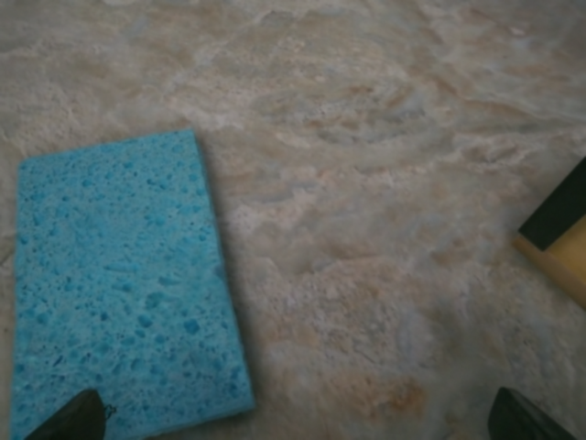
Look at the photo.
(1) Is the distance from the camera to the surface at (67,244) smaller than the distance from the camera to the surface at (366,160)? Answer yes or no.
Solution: yes
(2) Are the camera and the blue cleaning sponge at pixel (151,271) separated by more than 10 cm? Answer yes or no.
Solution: yes
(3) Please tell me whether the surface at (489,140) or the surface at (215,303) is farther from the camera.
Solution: the surface at (489,140)
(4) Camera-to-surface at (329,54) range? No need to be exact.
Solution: 24 cm
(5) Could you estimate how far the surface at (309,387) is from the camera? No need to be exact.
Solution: 15 cm
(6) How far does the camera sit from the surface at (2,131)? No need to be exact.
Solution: 21 cm
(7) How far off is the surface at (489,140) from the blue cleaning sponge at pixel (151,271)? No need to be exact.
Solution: 17 cm
